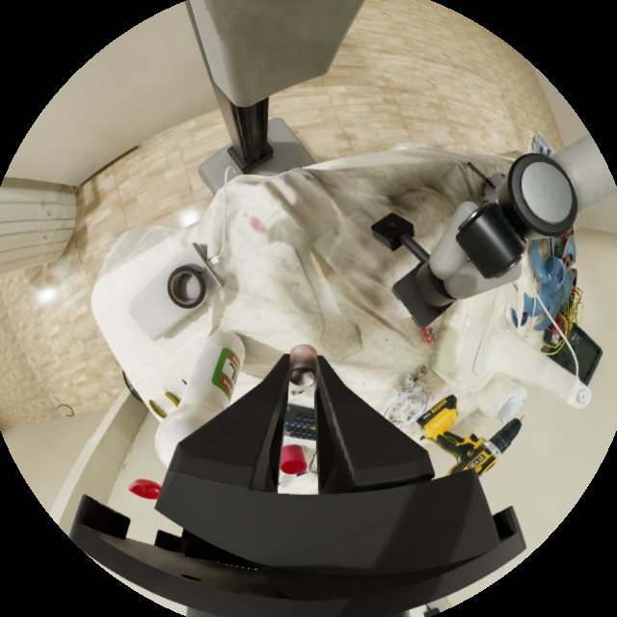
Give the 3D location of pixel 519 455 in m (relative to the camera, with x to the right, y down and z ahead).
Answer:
(0.601, 0.420, 0.351)

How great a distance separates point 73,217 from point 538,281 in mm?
2271

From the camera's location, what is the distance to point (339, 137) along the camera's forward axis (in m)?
1.026

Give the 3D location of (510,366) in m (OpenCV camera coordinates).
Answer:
(0.377, 0.109, 0.299)

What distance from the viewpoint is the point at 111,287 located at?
0.268 meters

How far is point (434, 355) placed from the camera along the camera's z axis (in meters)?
0.403

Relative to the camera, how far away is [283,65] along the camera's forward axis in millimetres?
163

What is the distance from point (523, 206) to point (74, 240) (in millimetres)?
1879

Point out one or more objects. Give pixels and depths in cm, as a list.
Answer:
- blue fan blade [547, 294]: 42.0 cm
- socket [304, 367]: 10.3 cm
- yellow cordless drill [481, 449]: 30.6 cm
- tangled wires [561, 319]: 48.4 cm

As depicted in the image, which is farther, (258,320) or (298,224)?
(258,320)

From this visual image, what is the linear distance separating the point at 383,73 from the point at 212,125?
1.180 meters

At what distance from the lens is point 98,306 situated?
0.271 m

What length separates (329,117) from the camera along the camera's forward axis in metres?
0.976

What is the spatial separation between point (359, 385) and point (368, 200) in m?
0.311

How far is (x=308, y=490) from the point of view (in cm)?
49.3

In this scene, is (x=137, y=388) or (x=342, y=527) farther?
(x=137, y=388)

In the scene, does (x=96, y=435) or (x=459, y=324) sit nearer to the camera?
(x=459, y=324)

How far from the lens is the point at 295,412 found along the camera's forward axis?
0.363 metres
